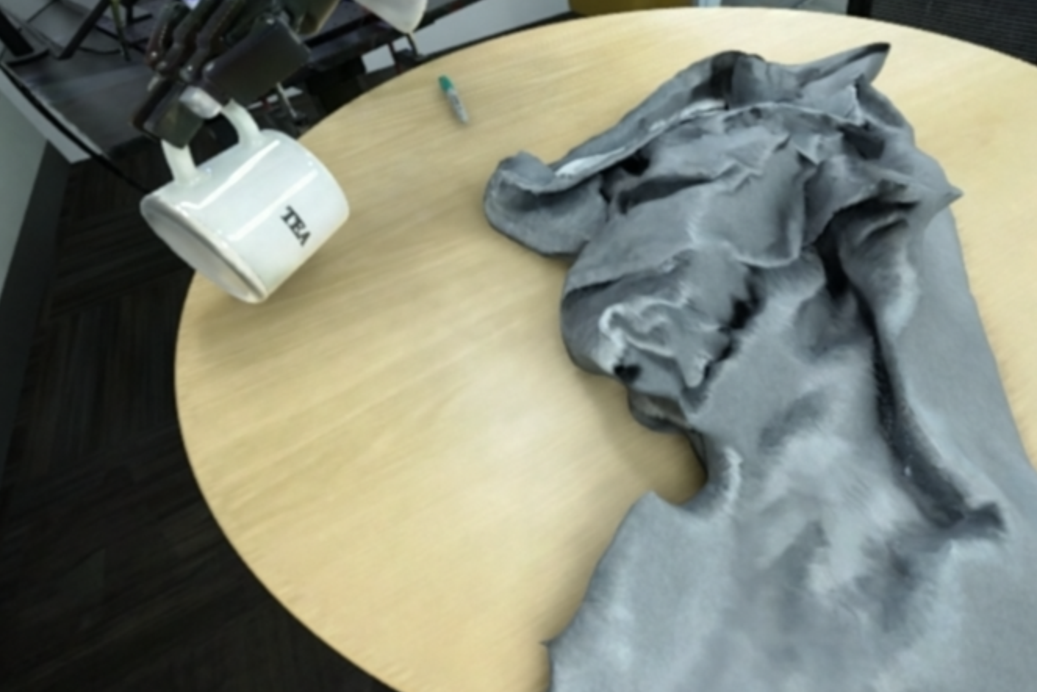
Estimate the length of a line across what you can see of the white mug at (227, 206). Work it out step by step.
True size ≈ 12.6 cm
Endpoints: (179, 255), (293, 141)
Size in pixels = sqrt((293 - 179)^2 + (255 - 141)^2) = 161 px
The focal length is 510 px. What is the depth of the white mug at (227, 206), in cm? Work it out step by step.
Depth = focal length * true size / size in pixels = 510 * 12.6 / 161 = 39.9 cm
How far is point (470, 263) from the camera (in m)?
0.446
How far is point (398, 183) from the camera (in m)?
0.540
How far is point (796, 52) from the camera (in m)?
0.668
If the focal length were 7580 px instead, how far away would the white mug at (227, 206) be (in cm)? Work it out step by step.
Depth = focal length * true size / size in pixels = 7580 * 12.6 / 161 = 593.2 cm
